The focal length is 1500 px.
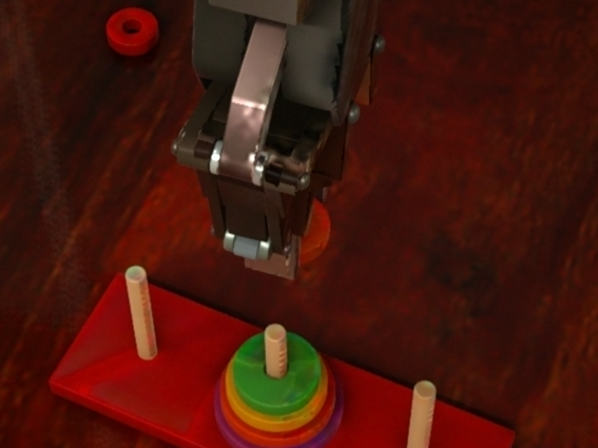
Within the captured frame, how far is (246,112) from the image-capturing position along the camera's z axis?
44.9 centimetres

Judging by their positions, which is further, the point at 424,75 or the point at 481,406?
the point at 424,75

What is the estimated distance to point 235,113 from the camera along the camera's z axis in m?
0.450

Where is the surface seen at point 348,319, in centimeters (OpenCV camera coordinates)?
(2.1, 4.1, 64.6)

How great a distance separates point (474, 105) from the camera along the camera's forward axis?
715 millimetres

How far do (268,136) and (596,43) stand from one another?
316 mm

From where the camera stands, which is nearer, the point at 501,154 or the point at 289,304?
the point at 289,304

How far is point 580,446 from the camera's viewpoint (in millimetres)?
612

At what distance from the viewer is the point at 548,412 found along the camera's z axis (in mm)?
621

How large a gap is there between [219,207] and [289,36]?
6.8cm

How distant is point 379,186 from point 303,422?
14.4cm

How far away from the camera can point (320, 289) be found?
655 mm

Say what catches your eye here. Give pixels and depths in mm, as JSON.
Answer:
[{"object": "red small ring", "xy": [138, 20], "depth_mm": 734}, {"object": "yellow block", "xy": [290, 423], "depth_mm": 580}, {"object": "green block", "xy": [302, 356], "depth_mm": 585}]

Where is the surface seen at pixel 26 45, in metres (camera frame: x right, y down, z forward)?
(-0.133, -0.087, 0.735)

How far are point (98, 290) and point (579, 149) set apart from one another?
232mm

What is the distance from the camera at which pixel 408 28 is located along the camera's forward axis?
2.438ft

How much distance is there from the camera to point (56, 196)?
68.2 cm

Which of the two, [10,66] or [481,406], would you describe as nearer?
[481,406]
